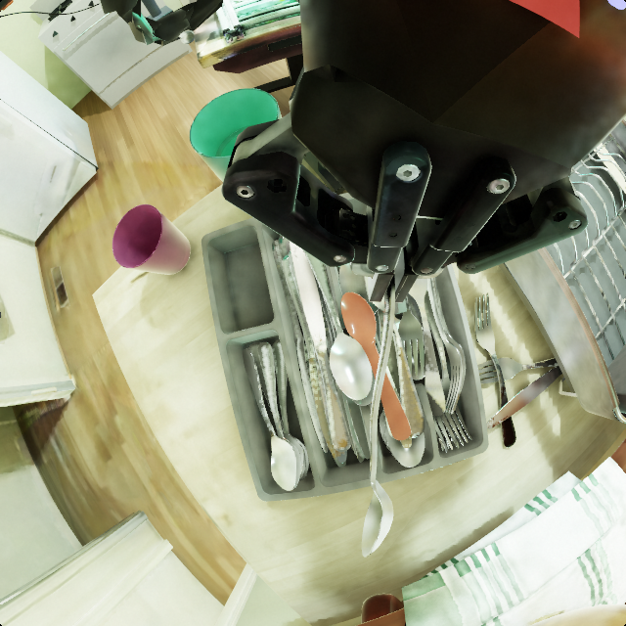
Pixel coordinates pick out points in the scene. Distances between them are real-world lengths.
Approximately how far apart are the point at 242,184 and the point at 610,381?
0.327m

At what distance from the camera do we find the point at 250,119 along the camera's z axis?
0.914 ft

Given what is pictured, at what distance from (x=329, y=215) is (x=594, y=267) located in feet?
1.353

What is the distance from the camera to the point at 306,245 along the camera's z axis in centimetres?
10.7

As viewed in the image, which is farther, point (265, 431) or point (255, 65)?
point (255, 65)

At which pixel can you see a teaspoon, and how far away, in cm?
[281,462], 29.5 cm

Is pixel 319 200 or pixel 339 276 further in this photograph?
pixel 339 276

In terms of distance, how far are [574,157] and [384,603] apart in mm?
397

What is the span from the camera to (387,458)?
0.312 metres

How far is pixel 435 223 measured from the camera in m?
0.095

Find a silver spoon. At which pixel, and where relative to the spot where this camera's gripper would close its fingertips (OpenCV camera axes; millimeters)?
[379, 522], offset (3, 150, -5)

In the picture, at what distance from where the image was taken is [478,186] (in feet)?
0.216

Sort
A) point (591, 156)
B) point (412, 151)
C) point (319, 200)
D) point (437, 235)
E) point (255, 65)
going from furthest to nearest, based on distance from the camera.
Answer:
point (255, 65) > point (591, 156) > point (319, 200) > point (437, 235) > point (412, 151)

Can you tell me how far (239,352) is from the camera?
1.104ft

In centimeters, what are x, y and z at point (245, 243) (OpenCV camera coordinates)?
(-8.0, -8.4, 35.2)

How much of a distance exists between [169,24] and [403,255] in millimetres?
126

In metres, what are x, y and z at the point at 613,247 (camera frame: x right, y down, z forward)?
(0.439, -0.095, 0.281)

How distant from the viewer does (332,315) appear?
12.14 inches

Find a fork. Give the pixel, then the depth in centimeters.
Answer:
(510, 369), 30.9 centimeters

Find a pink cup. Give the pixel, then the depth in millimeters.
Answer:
[140, 244], 339 millimeters

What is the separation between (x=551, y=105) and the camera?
0.083 feet
